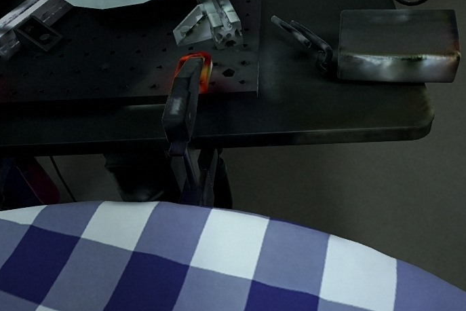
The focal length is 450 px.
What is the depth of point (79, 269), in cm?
28.4
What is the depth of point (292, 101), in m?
0.36
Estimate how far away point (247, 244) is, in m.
0.28
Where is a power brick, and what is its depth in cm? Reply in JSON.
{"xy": [371, 45], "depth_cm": 35.5}
